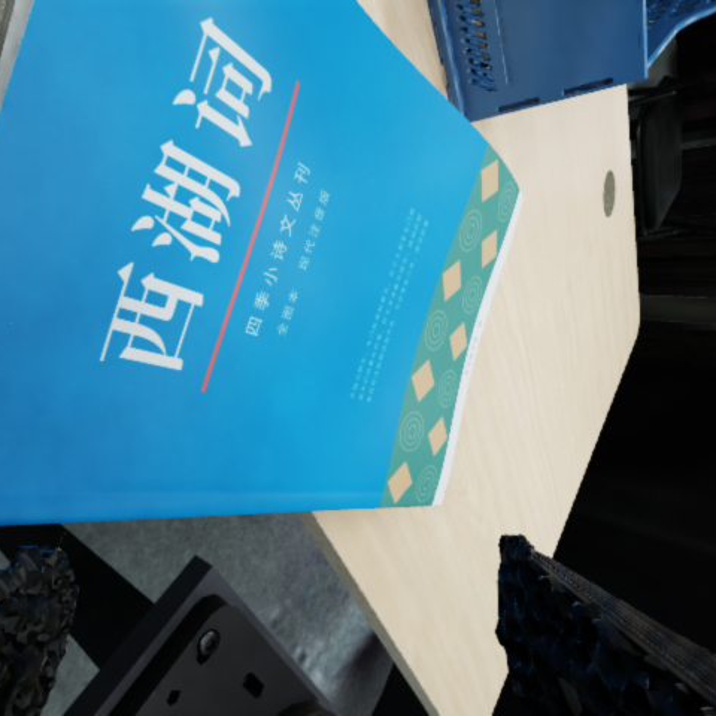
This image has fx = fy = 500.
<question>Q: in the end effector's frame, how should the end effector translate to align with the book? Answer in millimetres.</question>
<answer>10 mm to the left and 50 mm up</answer>
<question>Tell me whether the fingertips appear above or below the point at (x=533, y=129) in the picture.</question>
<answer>Below</answer>
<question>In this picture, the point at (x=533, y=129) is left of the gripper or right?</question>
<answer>Right</answer>
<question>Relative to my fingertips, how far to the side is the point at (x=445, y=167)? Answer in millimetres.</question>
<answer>65 mm to the right</answer>
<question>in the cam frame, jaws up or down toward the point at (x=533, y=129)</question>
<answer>Up</answer>
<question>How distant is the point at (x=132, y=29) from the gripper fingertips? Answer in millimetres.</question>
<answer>Approximately 117 mm</answer>
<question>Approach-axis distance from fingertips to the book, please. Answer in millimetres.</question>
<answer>Approximately 74 mm</answer>
